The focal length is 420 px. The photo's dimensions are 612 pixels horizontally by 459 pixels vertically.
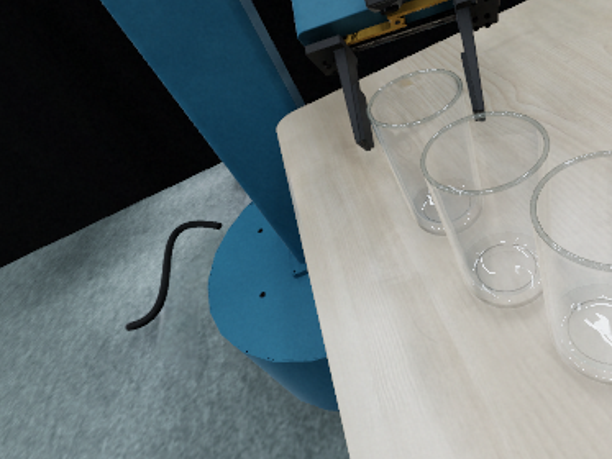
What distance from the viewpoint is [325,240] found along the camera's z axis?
0.37 m

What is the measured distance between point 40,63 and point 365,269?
46.17 inches

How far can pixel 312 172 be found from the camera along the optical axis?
445mm

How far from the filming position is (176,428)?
3.536 ft

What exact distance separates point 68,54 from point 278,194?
791mm

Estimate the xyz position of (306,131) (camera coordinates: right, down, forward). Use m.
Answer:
(0.011, -0.122, 0.510)

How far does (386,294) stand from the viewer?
11.78 inches

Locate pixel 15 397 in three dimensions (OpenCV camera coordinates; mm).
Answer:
(-807, 481, 1437)

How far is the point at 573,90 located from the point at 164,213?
1654mm

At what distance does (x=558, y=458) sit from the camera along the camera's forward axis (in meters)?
0.19

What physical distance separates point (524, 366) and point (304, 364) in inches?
20.12

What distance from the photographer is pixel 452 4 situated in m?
0.26

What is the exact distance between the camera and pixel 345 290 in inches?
12.58

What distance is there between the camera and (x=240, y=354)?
1.13 meters

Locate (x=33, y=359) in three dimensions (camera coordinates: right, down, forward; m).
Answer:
(-0.812, 0.398, 1.526)

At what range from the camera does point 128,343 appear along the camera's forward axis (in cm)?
136.6
